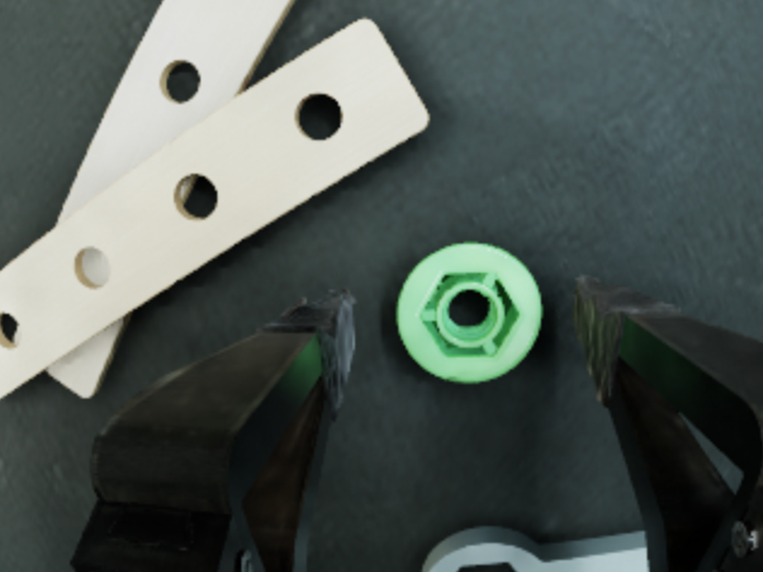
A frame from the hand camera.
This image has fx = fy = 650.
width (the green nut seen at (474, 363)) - 3.4 centimetres
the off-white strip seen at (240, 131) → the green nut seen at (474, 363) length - 7.9 centimetres
